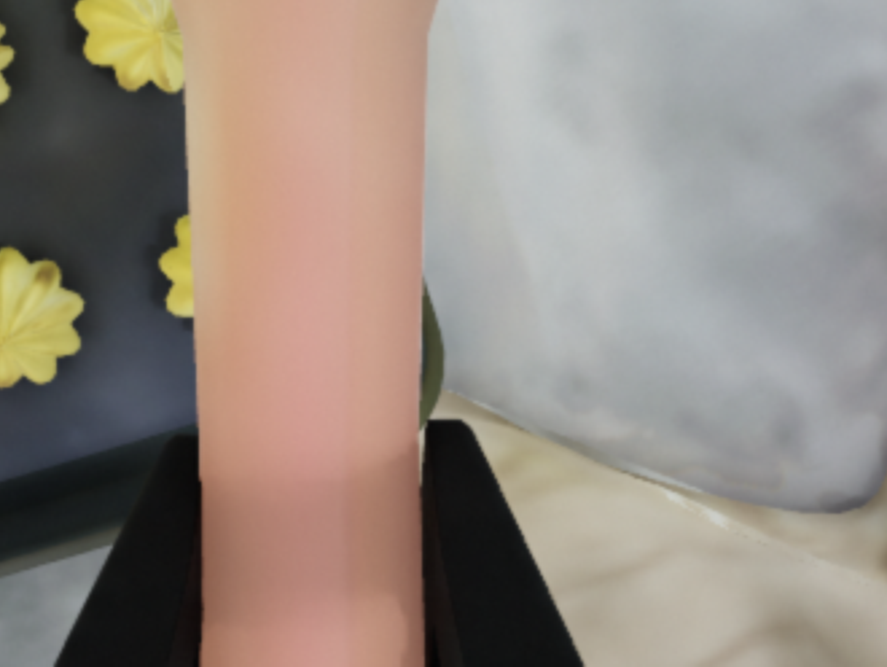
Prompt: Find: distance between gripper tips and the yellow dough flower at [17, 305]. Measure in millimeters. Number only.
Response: 244

